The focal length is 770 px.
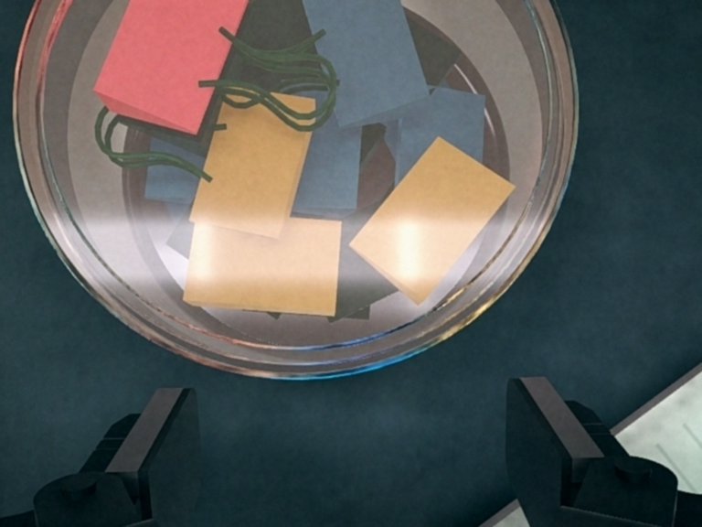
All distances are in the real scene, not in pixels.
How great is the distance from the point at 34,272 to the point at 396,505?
0.347ft

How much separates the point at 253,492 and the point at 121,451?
0.07m

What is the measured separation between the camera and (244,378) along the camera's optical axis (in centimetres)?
18.8

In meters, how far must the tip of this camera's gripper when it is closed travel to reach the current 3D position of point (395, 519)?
0.04

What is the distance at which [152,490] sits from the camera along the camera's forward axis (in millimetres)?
118

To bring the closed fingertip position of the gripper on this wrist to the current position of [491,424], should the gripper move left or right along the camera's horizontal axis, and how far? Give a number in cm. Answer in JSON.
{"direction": "right", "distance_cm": 3.4}

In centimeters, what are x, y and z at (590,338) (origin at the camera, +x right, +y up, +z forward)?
(6.0, -1.9, 19.2)

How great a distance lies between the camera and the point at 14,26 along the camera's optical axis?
199 mm

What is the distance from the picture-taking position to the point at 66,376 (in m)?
0.19

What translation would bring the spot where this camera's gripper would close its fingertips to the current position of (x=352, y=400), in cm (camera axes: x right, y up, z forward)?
(0.0, 0.0, 3.5)

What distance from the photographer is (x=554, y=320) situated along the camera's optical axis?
19.3 centimetres

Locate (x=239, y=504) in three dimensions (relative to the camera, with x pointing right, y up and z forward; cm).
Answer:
(-2.7, -5.8, 18.4)

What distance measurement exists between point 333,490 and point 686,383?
0.291 ft

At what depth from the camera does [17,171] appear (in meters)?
0.19

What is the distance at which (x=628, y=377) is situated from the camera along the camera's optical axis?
0.628 ft

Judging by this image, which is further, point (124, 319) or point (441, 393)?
point (441, 393)

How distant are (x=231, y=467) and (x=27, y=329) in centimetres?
6.0

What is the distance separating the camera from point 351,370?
131 mm

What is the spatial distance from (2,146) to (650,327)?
17.0 centimetres

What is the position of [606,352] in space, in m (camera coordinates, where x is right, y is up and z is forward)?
(0.064, -0.022, 0.192)

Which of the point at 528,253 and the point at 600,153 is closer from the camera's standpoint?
the point at 528,253

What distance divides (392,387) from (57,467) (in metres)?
0.08

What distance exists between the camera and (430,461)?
0.612 feet

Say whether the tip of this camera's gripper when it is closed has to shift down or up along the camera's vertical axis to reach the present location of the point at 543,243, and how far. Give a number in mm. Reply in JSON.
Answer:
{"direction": "up", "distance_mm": 38}

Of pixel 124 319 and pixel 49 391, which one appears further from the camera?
pixel 49 391
